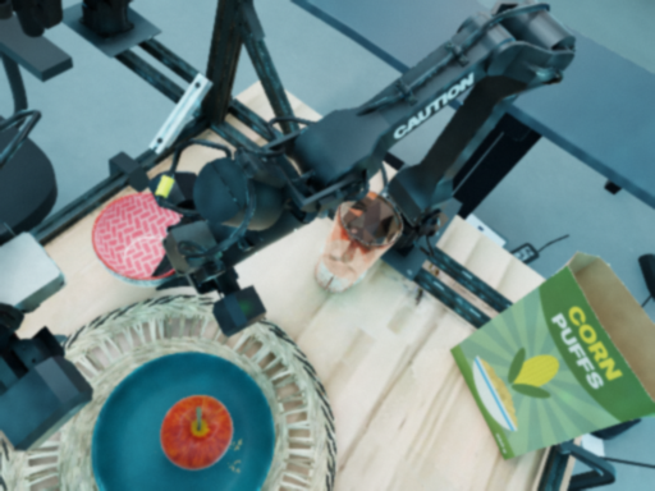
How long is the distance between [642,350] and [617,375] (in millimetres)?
68

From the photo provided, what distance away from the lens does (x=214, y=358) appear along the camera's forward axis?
2.051ft

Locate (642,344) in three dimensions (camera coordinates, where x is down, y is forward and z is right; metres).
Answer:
(0.110, 0.572, 0.350)

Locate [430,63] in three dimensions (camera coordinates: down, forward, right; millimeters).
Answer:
(-170, 481, 96)

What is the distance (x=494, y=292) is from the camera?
2.767ft

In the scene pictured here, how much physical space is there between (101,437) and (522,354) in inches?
19.78

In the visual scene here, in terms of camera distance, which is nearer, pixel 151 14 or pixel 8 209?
pixel 8 209

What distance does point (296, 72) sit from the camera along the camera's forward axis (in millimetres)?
2248

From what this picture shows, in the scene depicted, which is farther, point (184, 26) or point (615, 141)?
point (184, 26)

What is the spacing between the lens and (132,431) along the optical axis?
583mm

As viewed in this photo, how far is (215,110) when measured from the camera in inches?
32.96

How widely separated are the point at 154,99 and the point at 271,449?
165.3 centimetres

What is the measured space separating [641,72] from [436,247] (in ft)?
3.472

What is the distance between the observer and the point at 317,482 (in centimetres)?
61.8

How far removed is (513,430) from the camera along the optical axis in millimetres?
688

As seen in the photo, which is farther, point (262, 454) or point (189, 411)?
point (262, 454)

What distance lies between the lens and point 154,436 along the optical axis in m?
0.587
